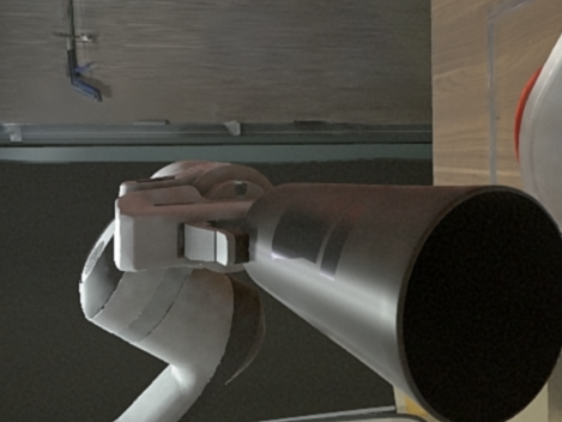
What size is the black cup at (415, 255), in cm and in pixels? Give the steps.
True size ≈ 13.2 cm
Edges: (319, 183), (557, 363)
Apparent size = √((557 - 319)² + (363 - 183)²) = 298 px
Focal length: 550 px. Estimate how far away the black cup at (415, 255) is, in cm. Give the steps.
Distance = focal length · true size / apparent size = 550 · 13.2 / 298 = 24.4 cm
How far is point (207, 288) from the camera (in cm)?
49.5
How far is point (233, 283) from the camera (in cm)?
52.5
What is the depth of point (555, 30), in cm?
68.5
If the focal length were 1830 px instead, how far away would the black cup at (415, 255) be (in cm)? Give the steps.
Distance = focal length · true size / apparent size = 1830 · 13.2 / 298 = 81.1 cm
